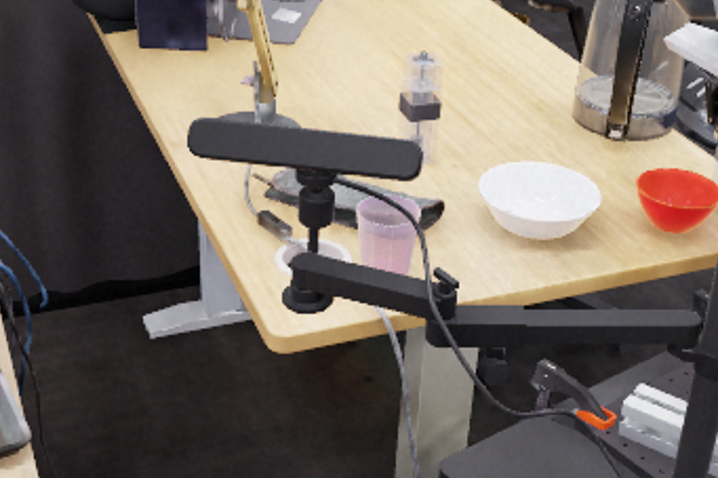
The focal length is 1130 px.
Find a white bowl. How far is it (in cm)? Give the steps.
Position in the image: (523, 190)
Endpoints: (484, 201), (600, 201)
Size in pixels = 600 - 484 = 116 px
True size ≈ 15.3 cm
Distance from the camera = focal length × true size / size in pixels = 1130 × 15.3 / 116 = 149.0 cm
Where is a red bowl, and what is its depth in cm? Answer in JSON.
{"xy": [697, 194], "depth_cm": 150.1}
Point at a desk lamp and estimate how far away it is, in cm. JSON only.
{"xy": [270, 87], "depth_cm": 164.8}
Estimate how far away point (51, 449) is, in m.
2.223
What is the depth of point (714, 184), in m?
1.476
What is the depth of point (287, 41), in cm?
197.0
